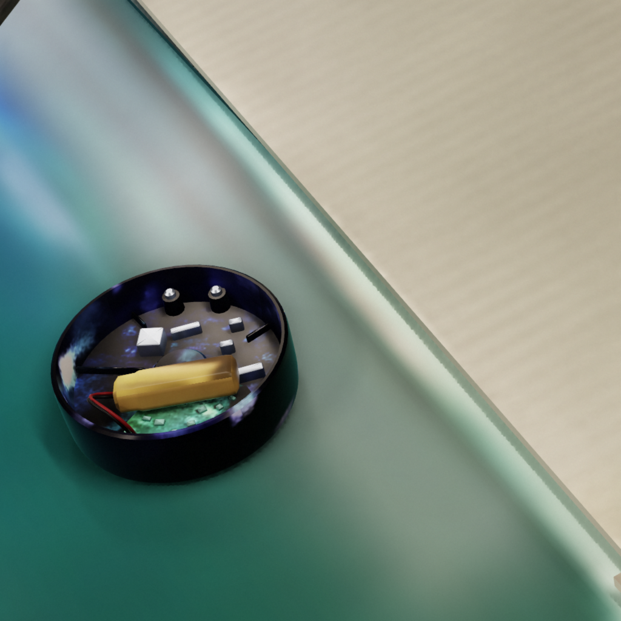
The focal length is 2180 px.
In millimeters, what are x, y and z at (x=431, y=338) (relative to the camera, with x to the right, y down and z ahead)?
(29, 7, 516)

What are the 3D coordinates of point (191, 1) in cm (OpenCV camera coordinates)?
(-3.4, -8.9, 62.6)

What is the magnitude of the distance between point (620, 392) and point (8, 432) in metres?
0.146

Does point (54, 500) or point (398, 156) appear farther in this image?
point (398, 156)

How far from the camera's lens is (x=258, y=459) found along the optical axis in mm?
501

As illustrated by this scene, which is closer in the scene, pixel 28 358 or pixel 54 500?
pixel 54 500

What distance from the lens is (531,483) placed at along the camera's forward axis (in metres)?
0.481

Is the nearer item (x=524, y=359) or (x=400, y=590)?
(x=400, y=590)

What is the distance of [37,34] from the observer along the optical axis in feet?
2.091

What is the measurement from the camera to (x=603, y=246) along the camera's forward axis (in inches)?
20.60

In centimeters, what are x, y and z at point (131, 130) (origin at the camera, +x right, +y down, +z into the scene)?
(-4.9, -4.9, 59.7)

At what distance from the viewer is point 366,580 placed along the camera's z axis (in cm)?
47.0

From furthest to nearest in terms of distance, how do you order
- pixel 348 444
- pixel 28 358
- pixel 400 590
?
pixel 28 358 > pixel 348 444 > pixel 400 590

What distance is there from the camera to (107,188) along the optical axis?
0.581 m

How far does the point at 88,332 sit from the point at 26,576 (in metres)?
0.066

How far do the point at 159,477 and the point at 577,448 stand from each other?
0.095 meters

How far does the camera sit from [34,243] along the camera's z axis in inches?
22.45

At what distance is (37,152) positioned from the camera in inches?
23.52

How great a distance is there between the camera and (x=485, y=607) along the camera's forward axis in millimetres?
459

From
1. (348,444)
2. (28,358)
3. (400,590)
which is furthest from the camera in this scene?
(28,358)

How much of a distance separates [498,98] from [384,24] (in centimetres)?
4.9

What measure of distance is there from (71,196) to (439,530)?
0.160m

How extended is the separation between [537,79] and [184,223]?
0.100m
